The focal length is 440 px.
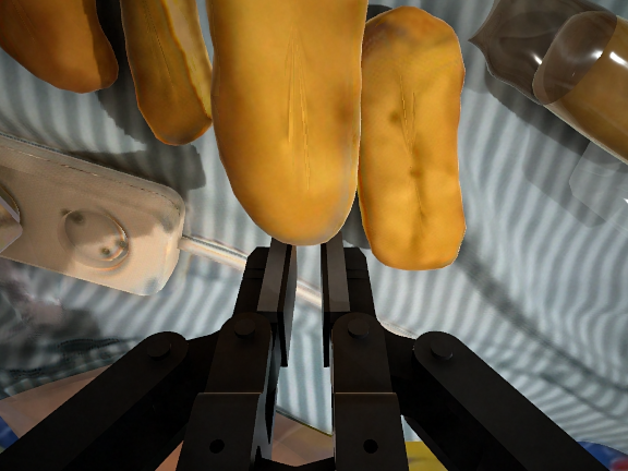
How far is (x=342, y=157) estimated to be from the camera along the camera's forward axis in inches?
4.34

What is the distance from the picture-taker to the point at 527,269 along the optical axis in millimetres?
245

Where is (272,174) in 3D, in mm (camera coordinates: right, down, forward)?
(-10, -15, 108)

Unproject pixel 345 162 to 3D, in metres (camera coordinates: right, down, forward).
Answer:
(0.008, -0.018, 0.112)

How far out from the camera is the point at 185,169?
22.4 cm

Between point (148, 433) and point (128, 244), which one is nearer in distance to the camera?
point (148, 433)

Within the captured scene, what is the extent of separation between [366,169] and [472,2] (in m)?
0.08

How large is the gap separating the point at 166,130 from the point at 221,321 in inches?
5.04

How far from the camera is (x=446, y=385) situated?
9.0cm

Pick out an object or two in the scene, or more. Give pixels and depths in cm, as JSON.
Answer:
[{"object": "power cord", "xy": [217, 254], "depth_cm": 24.0}, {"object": "fried stick", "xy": [291, 144], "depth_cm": 10.4}]

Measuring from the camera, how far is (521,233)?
24.0cm

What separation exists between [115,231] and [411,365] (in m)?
0.18

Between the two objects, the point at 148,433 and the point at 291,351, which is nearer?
the point at 148,433

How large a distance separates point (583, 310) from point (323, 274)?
21.7 cm

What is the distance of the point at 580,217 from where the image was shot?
236 mm

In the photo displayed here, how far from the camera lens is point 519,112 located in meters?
0.21

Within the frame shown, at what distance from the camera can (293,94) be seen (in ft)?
0.32

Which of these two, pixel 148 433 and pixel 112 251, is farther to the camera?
pixel 112 251
